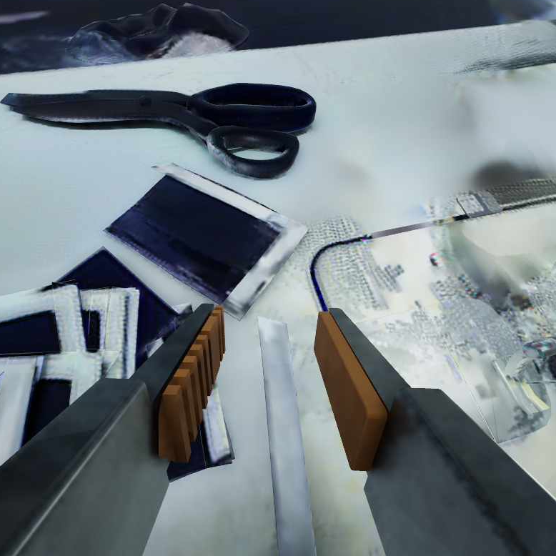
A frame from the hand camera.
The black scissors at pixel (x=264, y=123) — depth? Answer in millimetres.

184 millimetres

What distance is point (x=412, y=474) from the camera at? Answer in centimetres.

2.4 centimetres

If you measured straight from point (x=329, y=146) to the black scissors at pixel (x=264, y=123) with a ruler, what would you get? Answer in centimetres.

5.2 centimetres

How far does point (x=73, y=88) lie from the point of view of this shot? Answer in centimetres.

21.5 centimetres

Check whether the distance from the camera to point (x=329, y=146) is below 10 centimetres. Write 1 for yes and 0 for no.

0

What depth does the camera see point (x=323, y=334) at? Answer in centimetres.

6.0 centimetres

